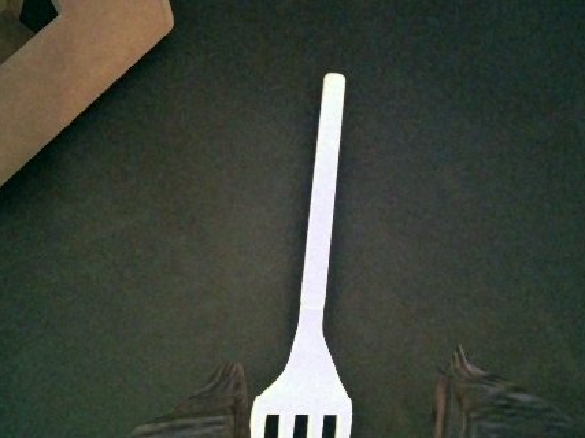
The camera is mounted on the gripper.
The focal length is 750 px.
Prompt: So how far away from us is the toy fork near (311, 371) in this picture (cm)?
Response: approx. 17.2 cm

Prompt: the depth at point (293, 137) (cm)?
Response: approx. 19.6 cm

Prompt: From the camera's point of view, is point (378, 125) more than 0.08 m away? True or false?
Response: true

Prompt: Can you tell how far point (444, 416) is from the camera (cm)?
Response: approx. 10.1 cm

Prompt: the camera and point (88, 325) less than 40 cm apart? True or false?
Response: true

